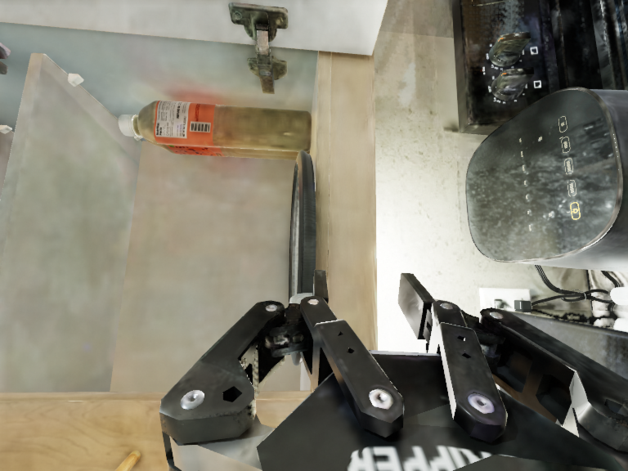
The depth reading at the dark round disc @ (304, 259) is 0.243 m.
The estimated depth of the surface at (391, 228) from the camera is 0.583 m.
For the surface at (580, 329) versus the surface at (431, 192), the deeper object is the surface at (431, 192).
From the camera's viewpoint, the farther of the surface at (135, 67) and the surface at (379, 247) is the surface at (379, 247).
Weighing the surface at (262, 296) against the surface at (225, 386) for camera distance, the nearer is the surface at (225, 386).
